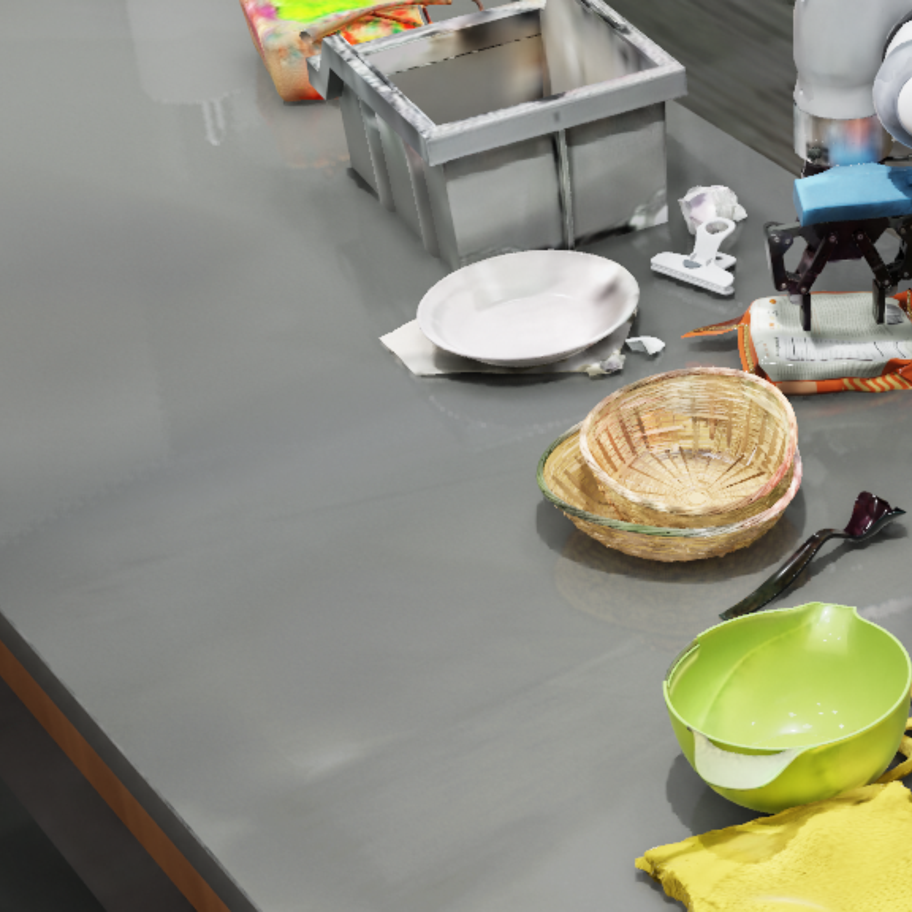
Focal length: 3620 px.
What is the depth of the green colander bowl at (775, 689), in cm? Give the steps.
Actual span ≈ 18.8 cm
Opposite edges: (677, 739), (911, 669)
Span in pixels = √((911 - 677)² + (739 - 669)²) = 244 px
Depth = focal length × actual span / span in pixels = 3620 × 18.8 / 244 = 278.9 cm
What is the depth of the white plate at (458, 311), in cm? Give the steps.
Actual span ≈ 20.8 cm
Opposite edges: (418, 322), (639, 294)
Span in pixels = √((639 - 418)² + (322 - 294)²) = 223 px
Depth = focal length × actual span / span in pixels = 3620 × 20.8 / 223 = 337.7 cm
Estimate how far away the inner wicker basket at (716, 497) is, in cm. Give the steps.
Actual span ≈ 18.8 cm
Opposite edges: (579, 448), (796, 448)
Span in pixels = 796 - 579 = 217 px
Depth = focal length × actual span / span in pixels = 3620 × 18.8 / 217 = 313.6 cm
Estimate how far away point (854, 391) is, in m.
3.241
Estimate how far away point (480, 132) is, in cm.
342.3
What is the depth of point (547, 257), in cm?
347.2
